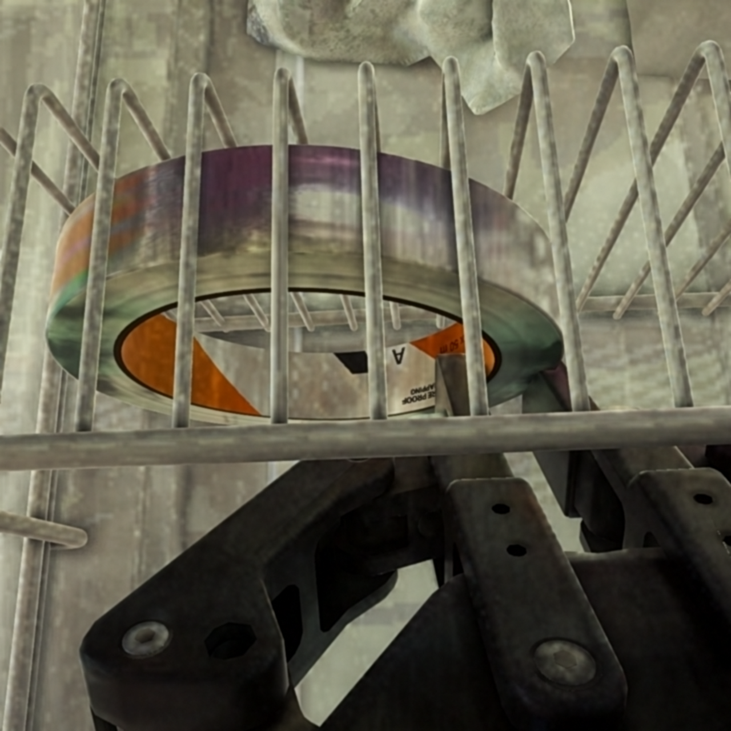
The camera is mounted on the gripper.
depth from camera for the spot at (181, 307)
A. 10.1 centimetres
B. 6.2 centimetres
A
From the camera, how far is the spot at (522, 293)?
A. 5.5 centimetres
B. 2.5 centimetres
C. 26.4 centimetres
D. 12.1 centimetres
D
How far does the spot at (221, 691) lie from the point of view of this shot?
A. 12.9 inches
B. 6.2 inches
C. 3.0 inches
C
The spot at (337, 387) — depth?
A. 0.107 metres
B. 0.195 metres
B
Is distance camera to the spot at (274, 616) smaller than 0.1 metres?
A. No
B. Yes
B
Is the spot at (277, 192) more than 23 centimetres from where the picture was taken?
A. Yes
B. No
B
